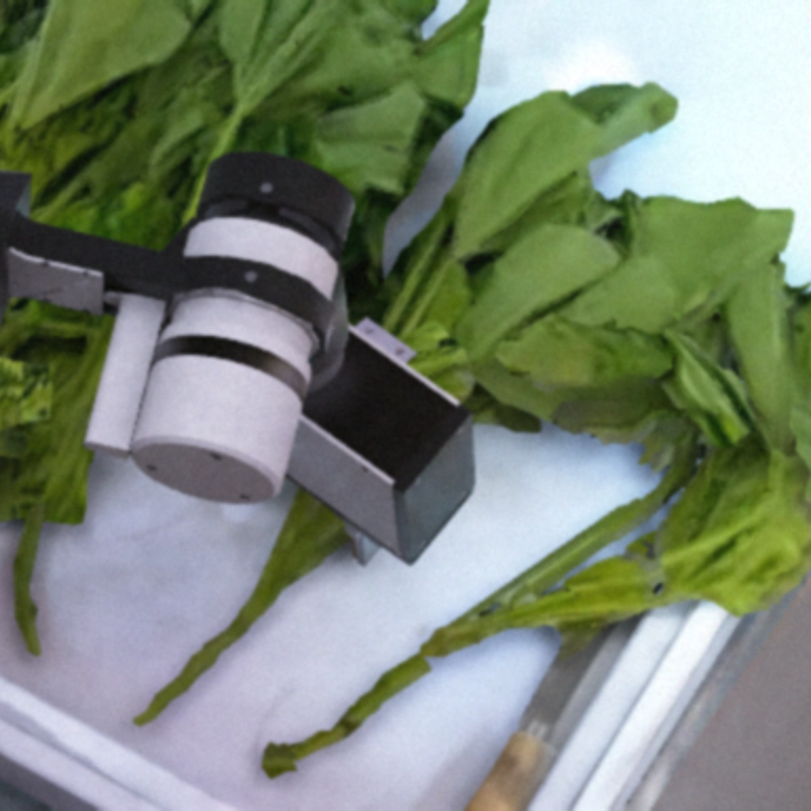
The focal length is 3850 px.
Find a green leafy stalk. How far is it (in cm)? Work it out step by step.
Location: (516, 178)
Opposite edges: (518, 432), (526, 99)
Span in the image = sqrt((526 - 518)**2 + (432 - 99)**2) = 333 px
Actual span ~ 14.9 cm
Distance = focal length * actual span / span in the image = 3850 * 14.9 / 333 = 172.3 cm
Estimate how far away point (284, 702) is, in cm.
165.2
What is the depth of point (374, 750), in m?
1.64
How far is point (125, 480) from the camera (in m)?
1.70
